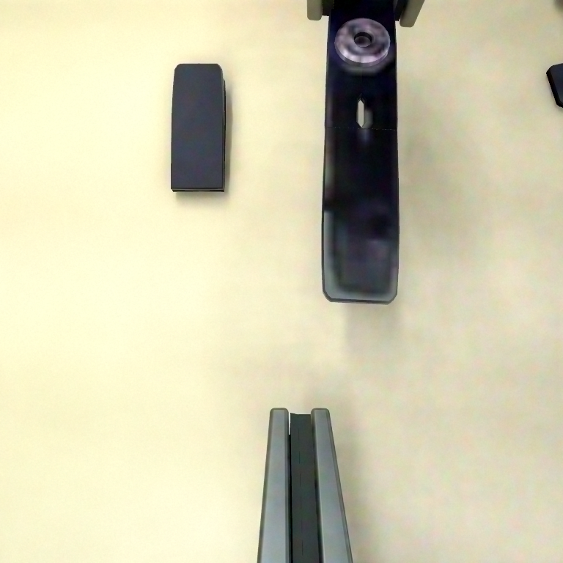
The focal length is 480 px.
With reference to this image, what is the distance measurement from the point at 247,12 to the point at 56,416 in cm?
17.2

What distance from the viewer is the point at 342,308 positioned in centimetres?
17.2

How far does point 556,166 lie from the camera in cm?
18.2

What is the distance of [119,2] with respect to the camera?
197 mm

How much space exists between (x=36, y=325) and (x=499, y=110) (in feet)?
0.63

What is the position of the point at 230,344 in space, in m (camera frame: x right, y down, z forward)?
(-0.018, 0.022, 0.169)

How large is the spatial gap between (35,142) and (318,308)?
0.415 ft

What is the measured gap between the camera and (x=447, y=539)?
15.6cm

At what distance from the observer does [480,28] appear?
0.19m

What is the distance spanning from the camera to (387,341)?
6.66 inches

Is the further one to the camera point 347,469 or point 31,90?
point 31,90

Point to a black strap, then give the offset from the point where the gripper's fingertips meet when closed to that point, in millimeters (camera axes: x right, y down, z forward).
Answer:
(204, 154), offset (-32, -87, 57)

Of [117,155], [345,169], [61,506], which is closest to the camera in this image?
[345,169]

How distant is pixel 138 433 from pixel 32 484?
0.04m

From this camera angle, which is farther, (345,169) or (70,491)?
(70,491)

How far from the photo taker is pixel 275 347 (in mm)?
169

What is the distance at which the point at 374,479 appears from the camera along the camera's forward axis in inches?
6.31

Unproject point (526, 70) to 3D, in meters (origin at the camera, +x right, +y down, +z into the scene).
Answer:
(0.097, -0.084, 0.190)
